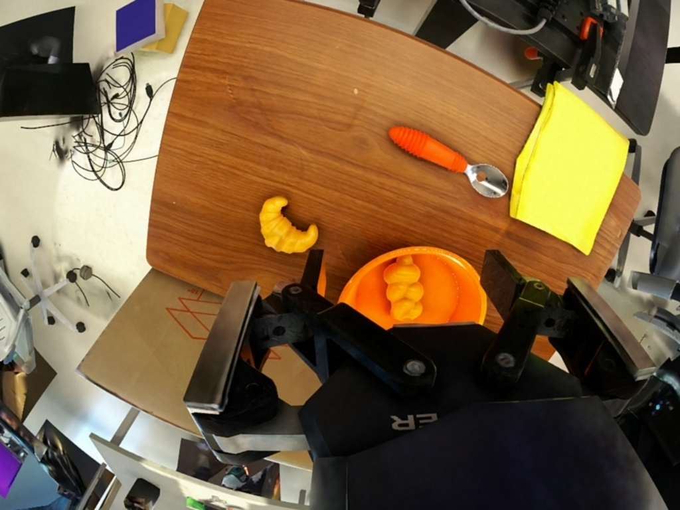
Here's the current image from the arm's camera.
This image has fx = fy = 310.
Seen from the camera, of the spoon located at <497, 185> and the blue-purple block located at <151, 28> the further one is the blue-purple block.
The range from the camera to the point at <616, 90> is 25 centimetres.
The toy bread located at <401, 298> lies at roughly 32 centimetres from the camera.
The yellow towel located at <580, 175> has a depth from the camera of 27 centimetres.
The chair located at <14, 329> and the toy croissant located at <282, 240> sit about 156 centimetres from each other.
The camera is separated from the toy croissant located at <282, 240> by 30 centimetres.
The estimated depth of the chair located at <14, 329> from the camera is 82 centimetres.
